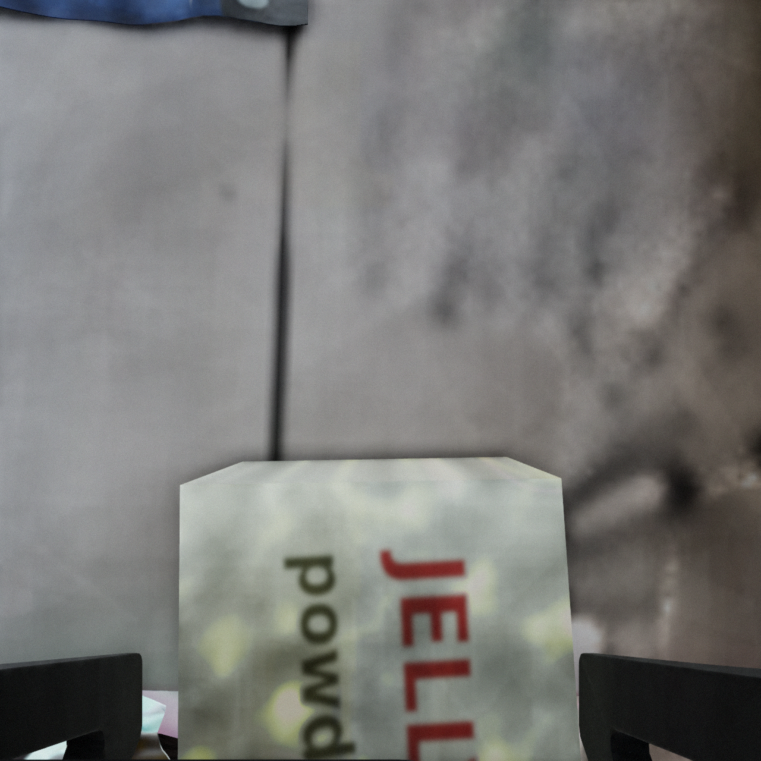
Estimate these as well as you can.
Depth aside, aligning with the surface at x=146, y=8 needs a move of 0.047 m left and 0.135 m up.
Depth aside, aligning with the surface at x=154, y=695 needs a move of 0.047 m left and 0.016 m down.
Depth aside, aligning with the surface at x=450, y=464 needs a move of 0.017 m right and 0.038 m up.
The fingertips would draw even with the surface at x=154, y=695 after a forward move of 0.030 m.
Along the gripper's pointing direction, the surface at x=146, y=8 lies ahead of the fingertips by 0.026 m.
Looking down the gripper's axis, the fingertips are behind the surface at x=450, y=464 by 0.013 m.
